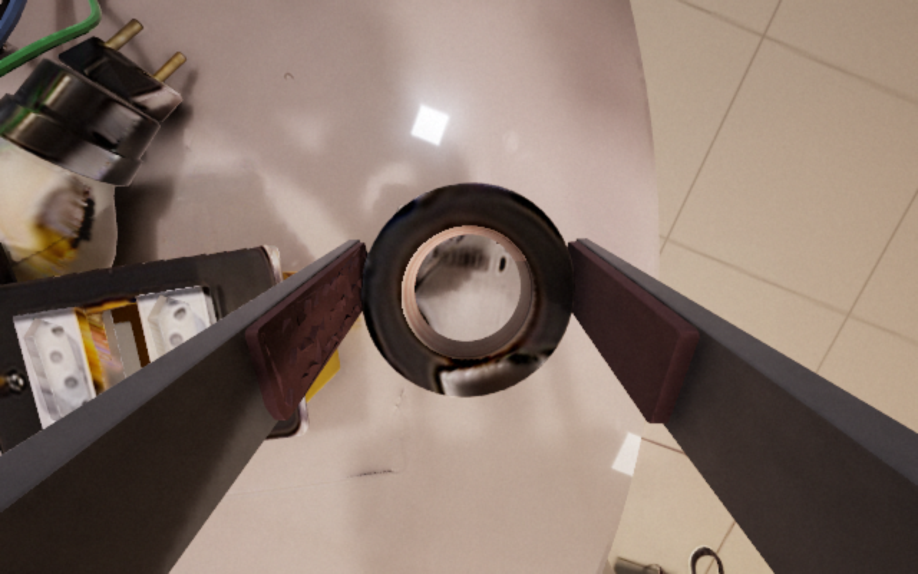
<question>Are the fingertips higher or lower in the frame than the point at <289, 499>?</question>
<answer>higher</answer>
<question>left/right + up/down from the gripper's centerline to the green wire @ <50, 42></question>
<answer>160 mm to the left, 75 mm up</answer>
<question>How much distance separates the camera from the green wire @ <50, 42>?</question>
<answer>113 mm</answer>
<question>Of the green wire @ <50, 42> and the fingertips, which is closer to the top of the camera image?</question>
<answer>the green wire @ <50, 42></answer>
